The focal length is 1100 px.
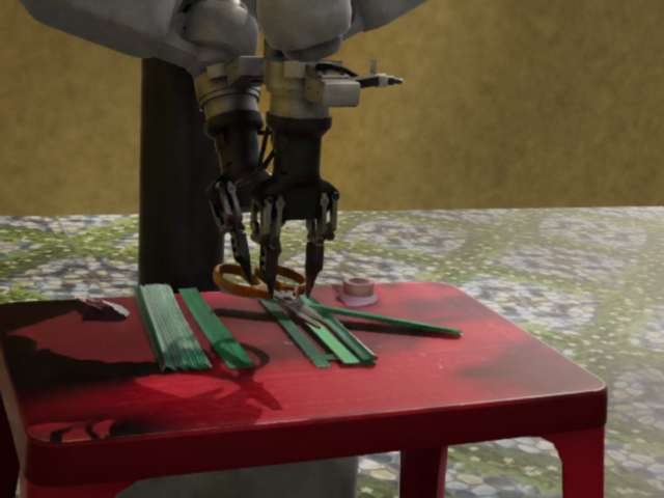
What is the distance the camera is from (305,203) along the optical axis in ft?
3.785

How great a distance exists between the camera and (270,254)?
1151 mm

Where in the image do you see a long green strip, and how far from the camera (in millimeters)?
[191,300], 1403 millimeters

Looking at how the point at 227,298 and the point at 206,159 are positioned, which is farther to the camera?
the point at 206,159

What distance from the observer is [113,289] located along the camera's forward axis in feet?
10.180

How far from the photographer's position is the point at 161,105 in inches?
61.49

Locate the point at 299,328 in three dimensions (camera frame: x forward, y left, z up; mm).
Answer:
(1327, 39, -96)

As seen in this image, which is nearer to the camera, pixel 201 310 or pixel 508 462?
pixel 201 310

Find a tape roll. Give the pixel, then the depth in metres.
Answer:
(350, 287), 1.454 metres

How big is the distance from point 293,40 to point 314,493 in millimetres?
763

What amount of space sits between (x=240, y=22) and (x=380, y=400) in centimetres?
47.6

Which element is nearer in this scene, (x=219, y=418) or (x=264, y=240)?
(x=219, y=418)

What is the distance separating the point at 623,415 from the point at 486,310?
3.797 ft

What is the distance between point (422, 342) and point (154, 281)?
49.9cm

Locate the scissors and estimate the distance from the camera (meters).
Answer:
(298, 304), 1.179 meters

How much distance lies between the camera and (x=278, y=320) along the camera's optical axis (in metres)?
1.342

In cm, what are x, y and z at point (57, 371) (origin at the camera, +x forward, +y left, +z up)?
(114.2, 28.4, -12.7)

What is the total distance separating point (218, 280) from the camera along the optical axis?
123.4cm

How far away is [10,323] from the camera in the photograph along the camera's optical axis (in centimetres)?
128.0

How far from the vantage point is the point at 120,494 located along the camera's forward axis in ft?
4.902
